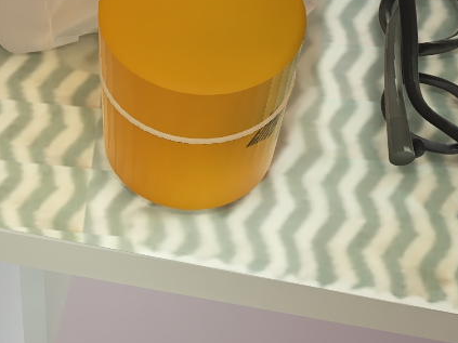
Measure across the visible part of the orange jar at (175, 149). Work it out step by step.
True size: about 8.7 cm
Edges: (103, 142), (271, 159)
Apparent size = sqrt((271 - 103)^2 + (159 - 142)^2) = 169 px
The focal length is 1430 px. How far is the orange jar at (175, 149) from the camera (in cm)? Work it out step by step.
Depth = focal length * true size / apparent size = 1430 * 8.7 / 169 = 73.6 cm
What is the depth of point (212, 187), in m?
0.722
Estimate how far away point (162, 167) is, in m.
0.709
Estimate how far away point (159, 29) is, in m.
0.670
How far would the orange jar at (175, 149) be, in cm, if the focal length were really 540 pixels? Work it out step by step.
Depth = focal length * true size / apparent size = 540 * 8.7 / 169 = 27.8 cm
